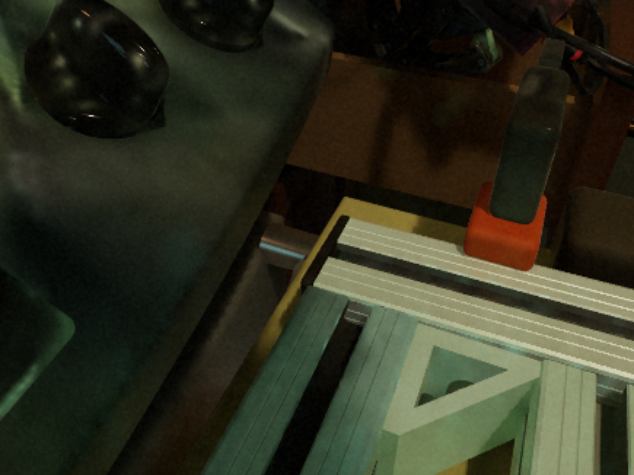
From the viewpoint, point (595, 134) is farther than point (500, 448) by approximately 5.5 inches.
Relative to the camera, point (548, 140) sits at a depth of 6.7 inches.
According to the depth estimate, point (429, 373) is 7.2 inches from the camera.
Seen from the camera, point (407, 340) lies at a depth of 6.8 inches.
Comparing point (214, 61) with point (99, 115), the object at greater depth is point (214, 61).
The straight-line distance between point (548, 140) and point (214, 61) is 5.6 inches.
